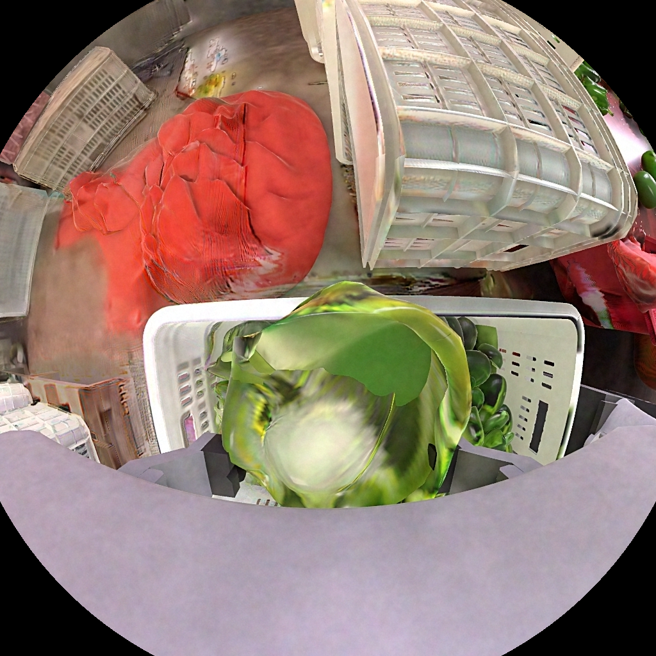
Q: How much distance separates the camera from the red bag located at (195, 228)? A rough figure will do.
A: 39 cm, roughly.
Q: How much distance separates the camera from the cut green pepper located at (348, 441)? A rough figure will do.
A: 7 cm, roughly.
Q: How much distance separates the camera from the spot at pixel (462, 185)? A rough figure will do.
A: 15 cm, roughly.
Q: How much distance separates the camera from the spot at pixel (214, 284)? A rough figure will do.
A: 43 cm, roughly.
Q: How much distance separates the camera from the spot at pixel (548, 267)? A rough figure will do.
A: 46 cm, roughly.
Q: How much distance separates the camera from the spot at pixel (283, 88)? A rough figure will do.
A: 46 cm, roughly.
